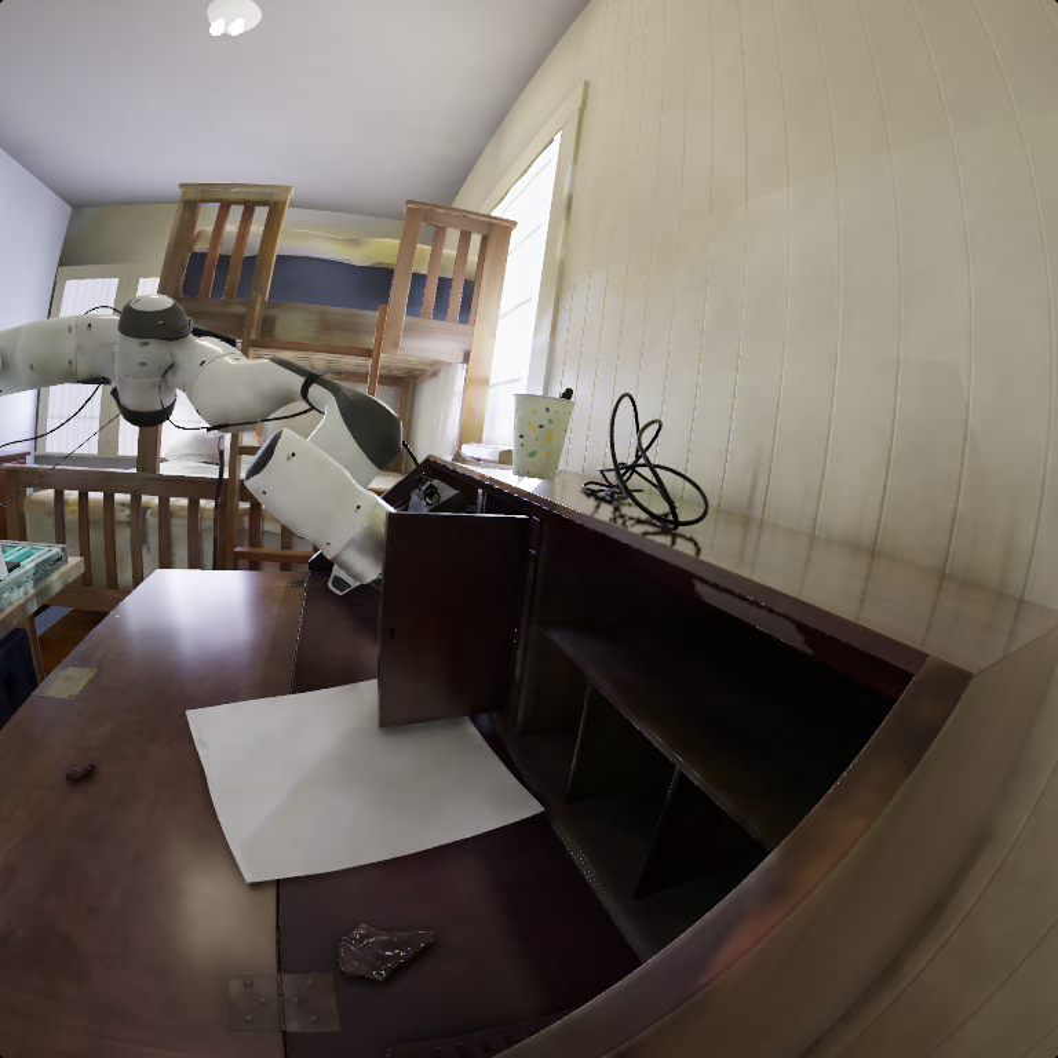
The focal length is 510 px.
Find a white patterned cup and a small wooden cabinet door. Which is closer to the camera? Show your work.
White patterned cup: pixel (546, 429), depth: about 66.4 cm
Small wooden cabinet door: pixel (469, 653), depth: about 51.6 cm
Compare the depths: 51.6 < 66.4
Answer: small wooden cabinet door
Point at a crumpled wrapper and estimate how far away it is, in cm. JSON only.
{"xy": [375, 963], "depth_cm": 21.8}
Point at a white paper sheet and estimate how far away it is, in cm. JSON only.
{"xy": [317, 791], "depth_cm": 37.2}
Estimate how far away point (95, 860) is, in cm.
22.0
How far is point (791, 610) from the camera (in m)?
0.200
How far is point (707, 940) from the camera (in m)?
0.116
